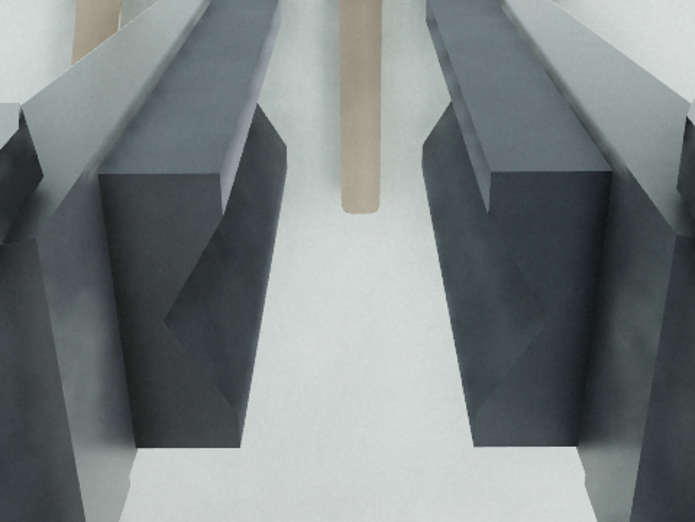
Question: How far is the wooden stick at (352, 35) from where the picture was taken?
Answer: approx. 117 mm

Question: From where this photo was taken, how far away is pixel (442, 251)?
Answer: approx. 89 mm

Question: Camera-to-pixel (542, 50) range?
Answer: approx. 80 mm

Question: how far away is pixel (215, 52) from the camera in this shot
Answer: approx. 84 mm

Question: Depth reading at pixel (613, 277)?
Answer: approx. 57 mm

Question: What's the depth to pixel (524, 319)?
Answer: approx. 65 mm

Question: From where this photo was taken, how far away is pixel (536, 38)?
Answer: approx. 84 mm

Question: Looking at this photo, what's the depth of pixel (488, 277)?
Answer: approx. 75 mm

